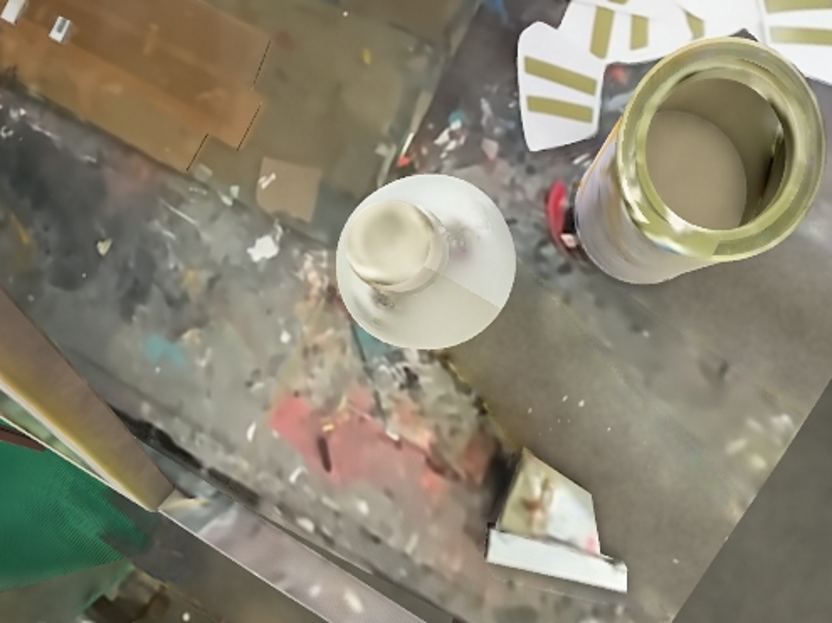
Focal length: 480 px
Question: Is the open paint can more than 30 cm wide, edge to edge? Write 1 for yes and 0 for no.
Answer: 0

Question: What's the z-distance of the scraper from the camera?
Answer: 37.8 cm

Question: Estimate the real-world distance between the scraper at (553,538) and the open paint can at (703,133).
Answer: 31.7 cm

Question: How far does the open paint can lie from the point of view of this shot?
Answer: 32.5 cm

